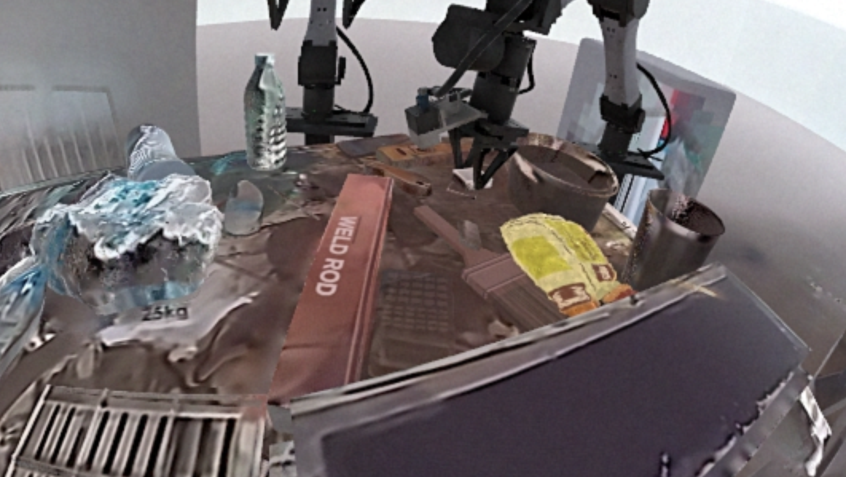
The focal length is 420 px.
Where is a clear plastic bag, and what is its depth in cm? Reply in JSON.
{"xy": [112, 249], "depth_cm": 31.5}
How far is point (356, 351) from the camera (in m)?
0.318
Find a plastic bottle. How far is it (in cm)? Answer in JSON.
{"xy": [271, 107], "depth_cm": 55.6}
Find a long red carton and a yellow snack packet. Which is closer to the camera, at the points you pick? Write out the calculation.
Long red carton: at (330, 299), depth ~ 36.0 cm
Yellow snack packet: at (553, 267), depth ~ 43.3 cm
Comparison: 36.0 < 43.3
Closer to the camera: long red carton
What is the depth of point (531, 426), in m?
0.247
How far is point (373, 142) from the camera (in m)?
0.736
